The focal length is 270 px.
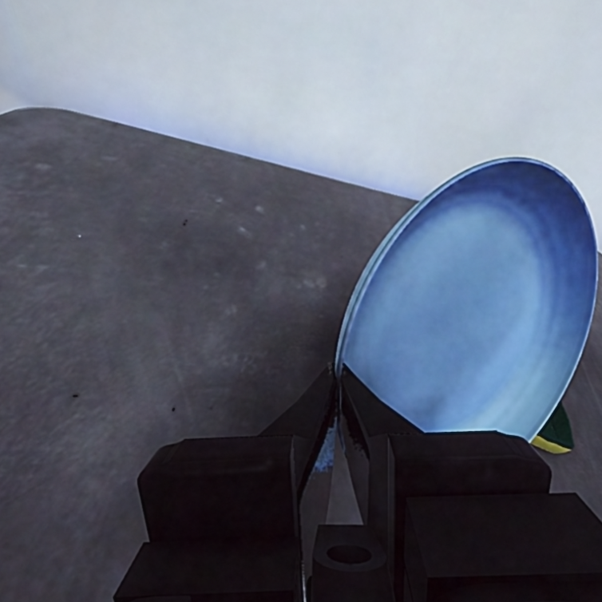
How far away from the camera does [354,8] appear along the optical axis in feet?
1.270

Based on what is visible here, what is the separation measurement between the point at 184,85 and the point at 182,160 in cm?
13.4

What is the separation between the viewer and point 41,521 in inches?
7.72

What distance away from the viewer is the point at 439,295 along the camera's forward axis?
150 mm

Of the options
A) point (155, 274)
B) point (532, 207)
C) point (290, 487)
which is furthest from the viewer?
point (155, 274)

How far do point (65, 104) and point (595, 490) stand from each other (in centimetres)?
95.3

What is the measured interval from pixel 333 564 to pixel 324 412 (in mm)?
53

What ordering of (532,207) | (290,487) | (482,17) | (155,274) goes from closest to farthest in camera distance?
(290,487)
(532,207)
(155,274)
(482,17)

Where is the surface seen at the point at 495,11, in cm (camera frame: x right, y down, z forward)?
(32.0, -47.3, 36.9)

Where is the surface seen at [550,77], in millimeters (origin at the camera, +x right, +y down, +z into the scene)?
(472, -420, 424)

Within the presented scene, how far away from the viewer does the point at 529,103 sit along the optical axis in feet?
1.500

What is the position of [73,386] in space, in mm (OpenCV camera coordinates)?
(-173, 63, 244)

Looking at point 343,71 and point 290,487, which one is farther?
point 343,71

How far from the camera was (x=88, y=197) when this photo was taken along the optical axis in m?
0.388

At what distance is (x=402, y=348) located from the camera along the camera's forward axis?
0.499ft

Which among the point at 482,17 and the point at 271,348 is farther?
the point at 482,17

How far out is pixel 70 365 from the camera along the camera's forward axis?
0.832 ft

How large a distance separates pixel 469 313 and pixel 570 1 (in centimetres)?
62.1

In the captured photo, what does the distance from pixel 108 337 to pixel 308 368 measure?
185mm

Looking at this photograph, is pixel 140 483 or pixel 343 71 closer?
pixel 140 483

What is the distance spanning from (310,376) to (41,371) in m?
0.216

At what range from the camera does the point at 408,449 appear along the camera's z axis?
0.163 feet

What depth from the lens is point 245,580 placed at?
2.01 inches
